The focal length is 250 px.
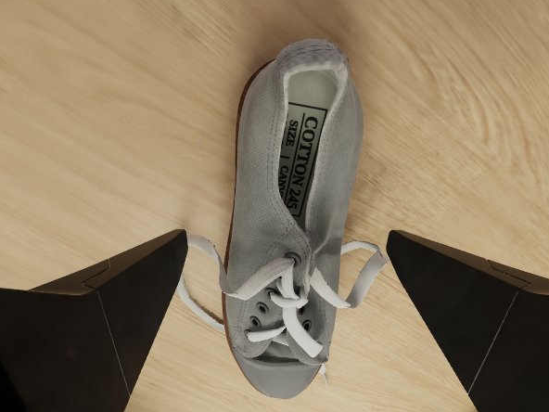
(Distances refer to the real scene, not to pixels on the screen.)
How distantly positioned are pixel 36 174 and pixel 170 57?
4.92 inches

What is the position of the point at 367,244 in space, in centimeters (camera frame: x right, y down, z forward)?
(5.8, 2.5, 16.1)

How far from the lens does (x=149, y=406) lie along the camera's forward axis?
27.9 cm

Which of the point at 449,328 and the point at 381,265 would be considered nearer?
the point at 449,328

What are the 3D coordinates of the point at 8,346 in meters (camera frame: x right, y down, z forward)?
(-0.041, 0.022, 0.037)

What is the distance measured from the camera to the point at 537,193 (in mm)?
187

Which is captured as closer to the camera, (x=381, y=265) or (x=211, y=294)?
(x=381, y=265)

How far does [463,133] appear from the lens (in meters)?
0.168

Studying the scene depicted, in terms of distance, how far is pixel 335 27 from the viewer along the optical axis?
143 millimetres

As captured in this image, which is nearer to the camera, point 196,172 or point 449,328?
point 449,328

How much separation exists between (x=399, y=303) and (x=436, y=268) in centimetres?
16.7

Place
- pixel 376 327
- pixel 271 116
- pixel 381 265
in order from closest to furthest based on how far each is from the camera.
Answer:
pixel 271 116 → pixel 381 265 → pixel 376 327

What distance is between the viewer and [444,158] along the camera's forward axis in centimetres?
17.5

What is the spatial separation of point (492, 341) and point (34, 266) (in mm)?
287

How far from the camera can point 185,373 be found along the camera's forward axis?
25.7 cm

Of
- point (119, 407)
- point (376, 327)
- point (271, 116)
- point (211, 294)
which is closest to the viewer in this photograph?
point (119, 407)

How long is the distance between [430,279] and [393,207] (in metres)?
0.111

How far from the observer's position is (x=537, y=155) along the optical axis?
6.92 inches

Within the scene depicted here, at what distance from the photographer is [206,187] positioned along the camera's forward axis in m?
0.178

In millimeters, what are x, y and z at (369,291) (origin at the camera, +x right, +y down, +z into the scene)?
(81, 74, 219)

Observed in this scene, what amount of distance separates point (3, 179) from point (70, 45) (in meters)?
0.107

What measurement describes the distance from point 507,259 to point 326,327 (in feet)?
0.527

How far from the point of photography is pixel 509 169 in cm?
17.9
